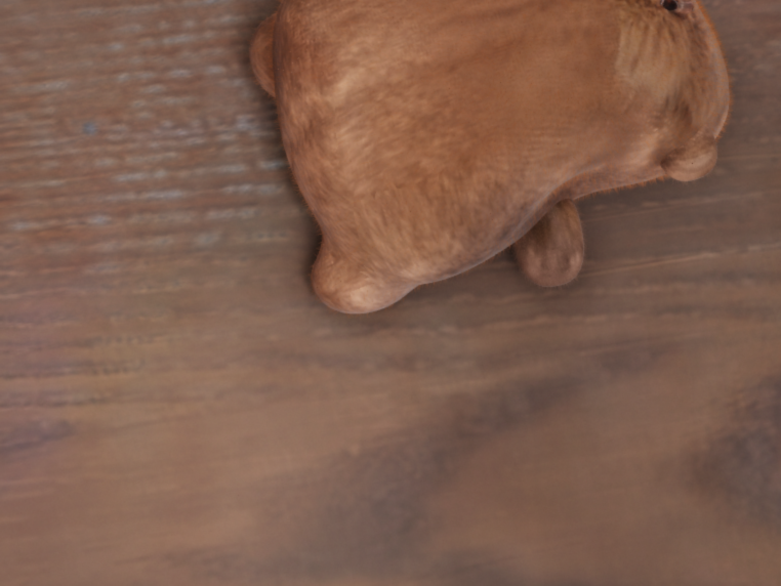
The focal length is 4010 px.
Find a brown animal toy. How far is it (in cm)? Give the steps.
Location: (570, 82)
Edge pixels: (282, 138), (732, 77)
Size in the image = √((732 − 282)² + (138 − 77)²) = 454 px
Physical size ≈ 10.8 cm
Depth = focal length × physical size ÷ size in the image = 4010 × 10.8 ÷ 454 = 95.4 cm
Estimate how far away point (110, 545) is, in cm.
94.0
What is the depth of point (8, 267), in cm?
96.5
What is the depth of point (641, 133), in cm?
92.5
